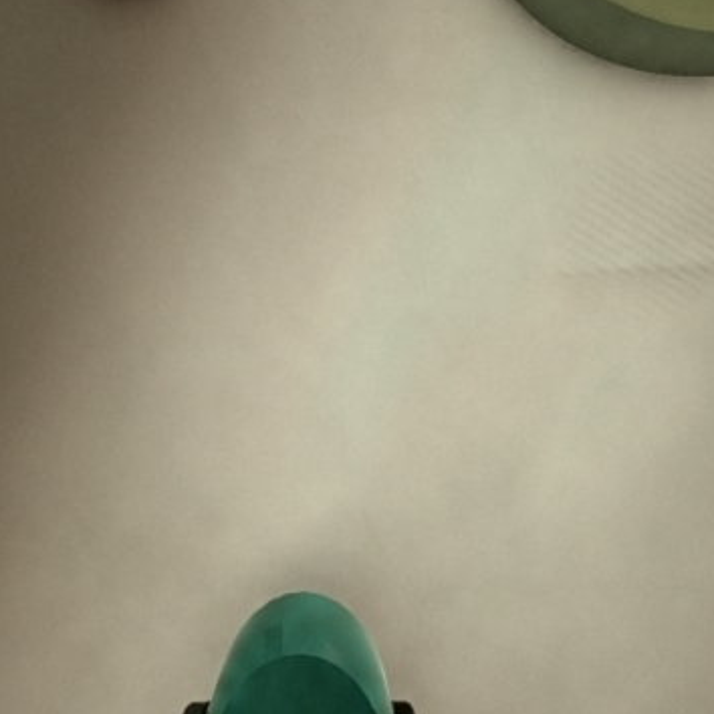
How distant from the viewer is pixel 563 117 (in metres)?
0.13

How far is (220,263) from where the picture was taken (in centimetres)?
11.8

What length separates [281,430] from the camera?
0.12 meters

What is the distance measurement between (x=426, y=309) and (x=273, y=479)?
0.07m

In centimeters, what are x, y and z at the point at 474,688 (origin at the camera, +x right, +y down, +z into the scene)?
(3.7, 11.0, 12.5)

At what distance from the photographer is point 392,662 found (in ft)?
0.40

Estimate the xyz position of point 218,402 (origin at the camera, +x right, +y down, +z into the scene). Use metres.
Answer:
(-0.043, 0.016, 0.117)

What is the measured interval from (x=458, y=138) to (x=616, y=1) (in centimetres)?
4.6

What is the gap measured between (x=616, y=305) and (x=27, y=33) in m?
0.19

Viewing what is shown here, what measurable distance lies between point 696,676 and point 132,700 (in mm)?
183

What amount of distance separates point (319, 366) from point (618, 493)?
0.331ft

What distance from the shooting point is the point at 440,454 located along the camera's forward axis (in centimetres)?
12.5

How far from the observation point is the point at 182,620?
0.374 feet

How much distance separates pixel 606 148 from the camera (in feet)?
0.43

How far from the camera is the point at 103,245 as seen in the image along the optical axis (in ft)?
0.38

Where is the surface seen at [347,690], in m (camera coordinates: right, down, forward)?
(-0.002, 0.064, 0.070)

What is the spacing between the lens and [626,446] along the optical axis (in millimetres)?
132

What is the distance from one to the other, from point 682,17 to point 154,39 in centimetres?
13.8
